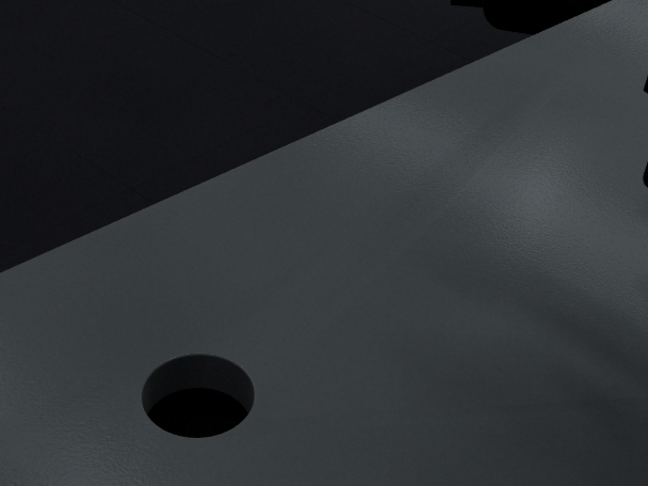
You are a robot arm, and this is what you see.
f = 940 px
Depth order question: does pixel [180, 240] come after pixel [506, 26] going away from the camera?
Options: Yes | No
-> No
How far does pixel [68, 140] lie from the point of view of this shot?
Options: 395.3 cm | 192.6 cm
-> 192.6 cm
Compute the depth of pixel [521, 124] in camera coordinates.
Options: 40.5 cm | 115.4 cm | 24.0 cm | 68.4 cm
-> 68.4 cm
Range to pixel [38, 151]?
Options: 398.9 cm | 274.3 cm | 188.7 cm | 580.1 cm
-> 188.7 cm
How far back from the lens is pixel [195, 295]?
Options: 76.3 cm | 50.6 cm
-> 50.6 cm
